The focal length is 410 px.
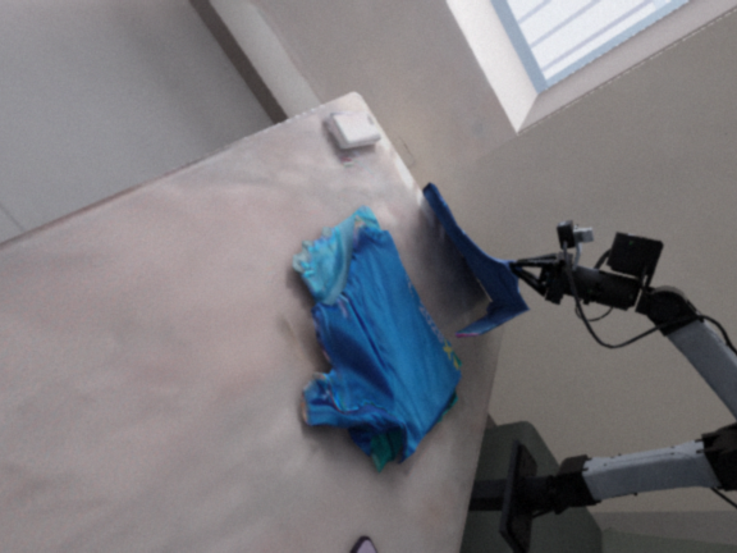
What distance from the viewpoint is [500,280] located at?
810 millimetres

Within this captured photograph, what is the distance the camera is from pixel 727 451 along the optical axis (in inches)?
23.12

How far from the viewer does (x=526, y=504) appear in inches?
31.36

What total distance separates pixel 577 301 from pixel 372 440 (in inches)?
13.97

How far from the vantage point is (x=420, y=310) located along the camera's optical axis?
30.45 inches

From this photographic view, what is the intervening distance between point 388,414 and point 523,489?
0.43m

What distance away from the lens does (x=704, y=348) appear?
0.60m

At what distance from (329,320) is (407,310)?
0.19 m

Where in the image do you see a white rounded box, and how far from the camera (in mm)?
[357, 129], 831 mm

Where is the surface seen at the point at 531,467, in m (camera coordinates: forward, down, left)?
(0.884, 0.419, -0.357)

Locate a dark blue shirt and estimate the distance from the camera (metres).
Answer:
(500, 293), 0.873 metres

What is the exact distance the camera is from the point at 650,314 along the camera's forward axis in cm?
62.4

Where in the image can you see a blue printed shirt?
(385, 315)

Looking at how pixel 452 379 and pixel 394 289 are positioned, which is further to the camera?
pixel 452 379

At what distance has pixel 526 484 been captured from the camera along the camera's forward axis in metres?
0.81

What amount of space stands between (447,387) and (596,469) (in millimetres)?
302

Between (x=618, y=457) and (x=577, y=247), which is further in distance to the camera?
(x=618, y=457)

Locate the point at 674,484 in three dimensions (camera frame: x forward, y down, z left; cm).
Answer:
(64.7, 33.8, -49.7)

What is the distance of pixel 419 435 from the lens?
62.4cm

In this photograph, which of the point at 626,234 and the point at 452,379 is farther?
the point at 452,379
